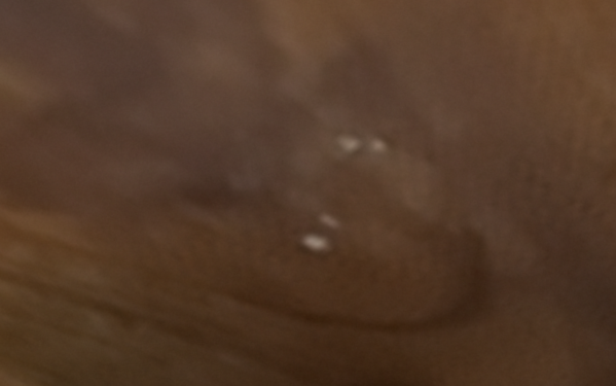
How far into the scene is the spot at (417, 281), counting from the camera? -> 10.4 centimeters
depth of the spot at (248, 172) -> 9.4 centimeters
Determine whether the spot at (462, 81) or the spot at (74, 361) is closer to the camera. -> The spot at (462, 81)
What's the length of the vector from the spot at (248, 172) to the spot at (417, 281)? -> 2.7 centimeters
